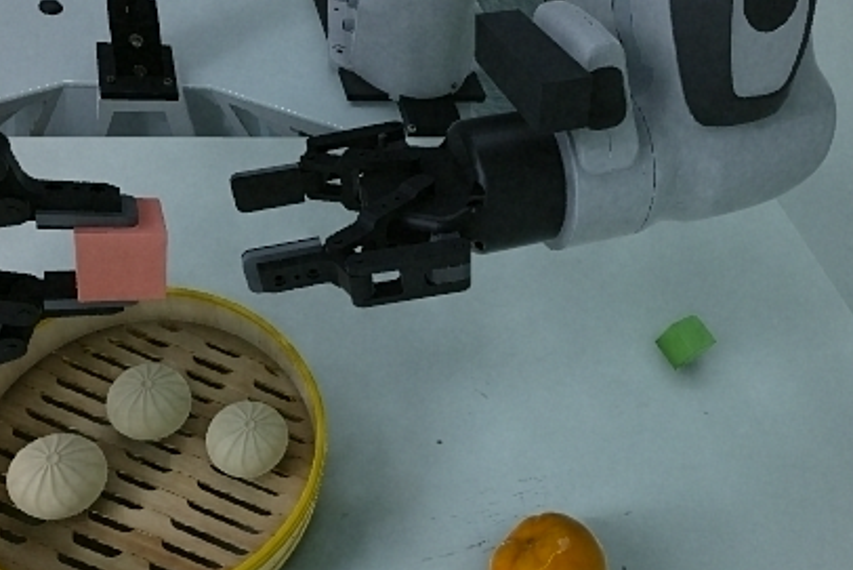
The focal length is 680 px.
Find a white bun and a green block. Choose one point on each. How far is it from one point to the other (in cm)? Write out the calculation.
White bun: pixel (49, 476), depth ~ 39.1 cm
Green block: pixel (675, 337), depth ~ 64.8 cm
Difference in the image plane ~ 44.4 cm
Depth difference = 64.8 - 39.1 = 25.7 cm
Straight-line distance = sqrt(difference in the image plane**2 + depth difference**2) = sqrt(44.4**2 + 25.7**2) = 51.3 cm
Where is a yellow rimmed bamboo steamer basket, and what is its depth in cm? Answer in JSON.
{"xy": [223, 322], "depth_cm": 50.6}
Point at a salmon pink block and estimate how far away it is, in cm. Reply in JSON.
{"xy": [137, 253], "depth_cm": 29.4}
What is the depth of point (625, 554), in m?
0.540
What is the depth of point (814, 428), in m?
0.672
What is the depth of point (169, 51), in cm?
70.8
